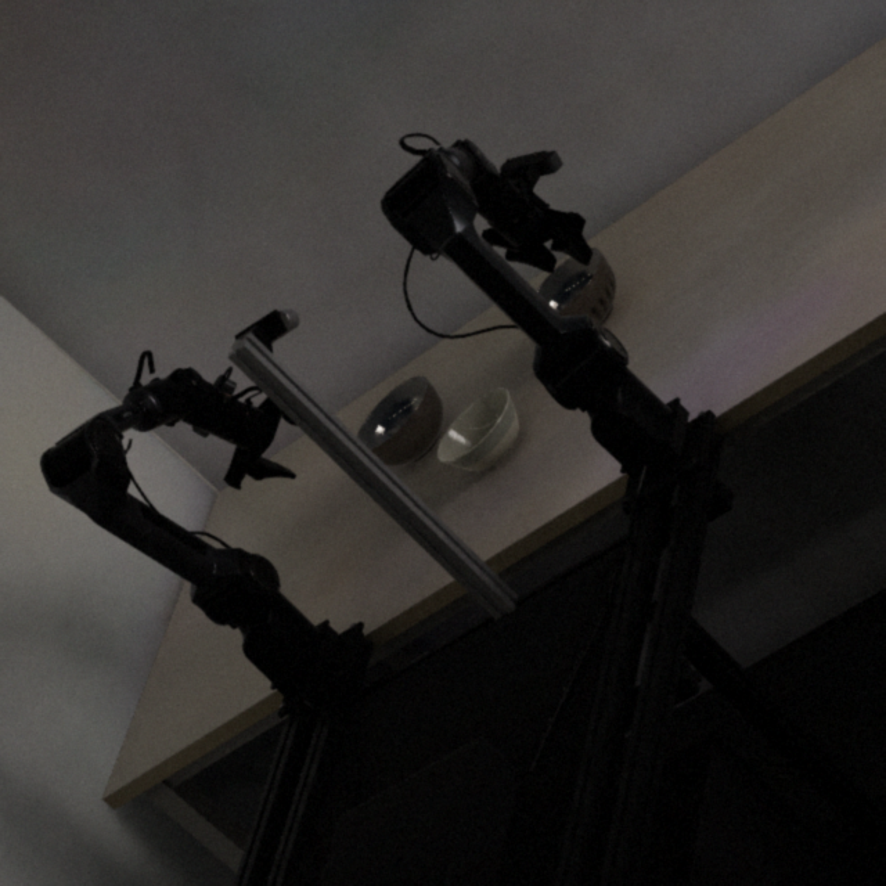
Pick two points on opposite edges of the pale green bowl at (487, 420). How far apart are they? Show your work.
Actual size ≈ 11.5 cm
Edge pixels: (452, 465), (512, 404)
Size in the image = √((512 - 452)² + (465 - 404)²) = 86 px
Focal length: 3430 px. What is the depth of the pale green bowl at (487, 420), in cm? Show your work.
Distance = focal length · actual size / size in the image = 3430 · 11.5 / 86 = 458.7 cm
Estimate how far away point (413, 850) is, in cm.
384.0
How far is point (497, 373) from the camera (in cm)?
483.9
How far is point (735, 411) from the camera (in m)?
4.20
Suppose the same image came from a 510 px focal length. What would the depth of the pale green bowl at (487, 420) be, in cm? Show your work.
Distance = focal length · actual size / size in the image = 510 · 11.5 / 86 = 68.2 cm
